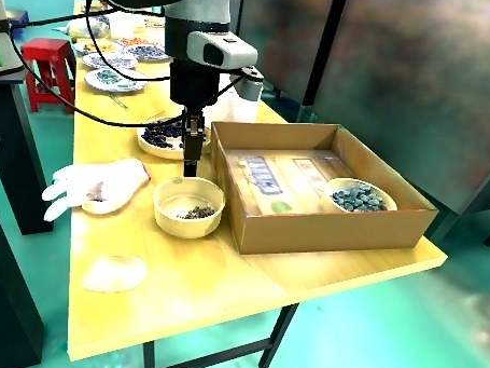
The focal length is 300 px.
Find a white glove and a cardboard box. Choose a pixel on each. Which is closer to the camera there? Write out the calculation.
White glove: at (127, 176), depth ≈ 57.9 cm
Cardboard box: at (293, 178), depth ≈ 64.6 cm
Compare the depths: 57.9 < 64.6
Closer: white glove
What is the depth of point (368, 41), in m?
1.53
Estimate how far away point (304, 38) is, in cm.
191.4
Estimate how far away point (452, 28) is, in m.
1.18
